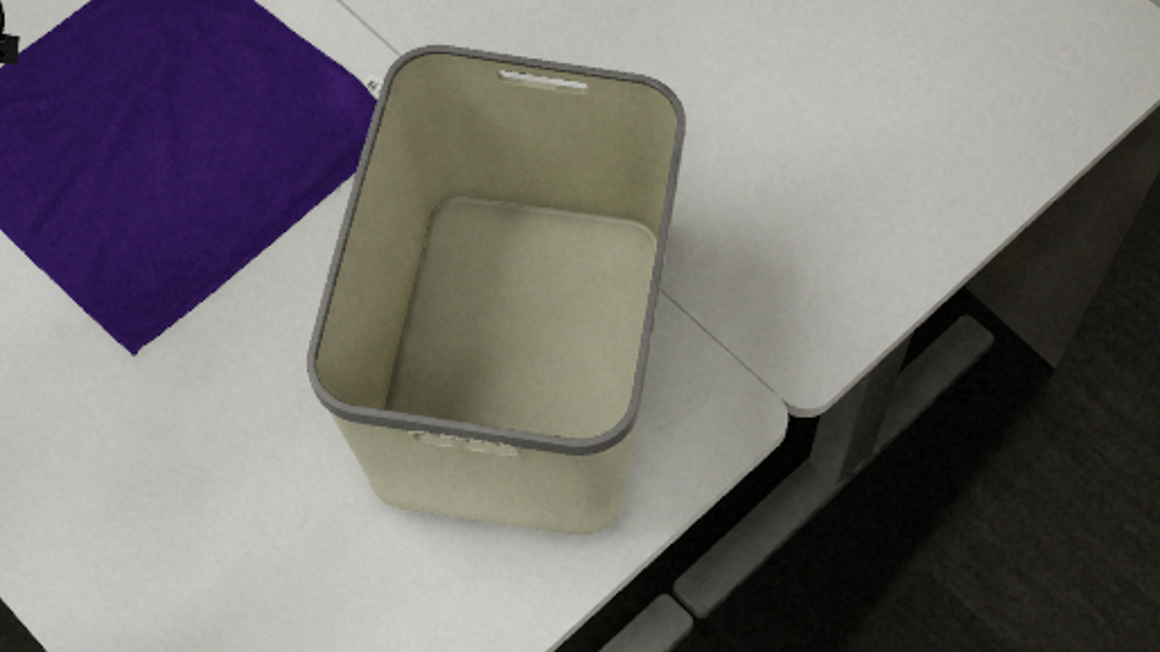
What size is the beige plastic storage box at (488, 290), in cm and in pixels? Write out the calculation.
Physical span: about 38.7 cm
Endpoints: (451, 516), (528, 56)
Span in the image = sqrt((528 - 451)^2 + (516 - 56)^2) = 466 px
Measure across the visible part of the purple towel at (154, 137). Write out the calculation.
Physical span: about 33.3 cm
Endpoints: (22, 250), (286, 26)
Span in the image = sqrt((286 - 22)^2 + (250 - 26)^2) = 346 px
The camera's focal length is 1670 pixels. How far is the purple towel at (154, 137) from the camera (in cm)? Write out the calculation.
Distance = focal length * physical span / span in the image = 1670 * 33.3 / 346 = 160.7 cm
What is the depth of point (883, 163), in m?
1.60
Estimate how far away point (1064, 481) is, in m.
2.28
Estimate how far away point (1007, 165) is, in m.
1.60
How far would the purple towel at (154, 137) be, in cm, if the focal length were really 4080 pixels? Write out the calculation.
Distance = focal length * physical span / span in the image = 4080 * 33.3 / 346 = 392.7 cm
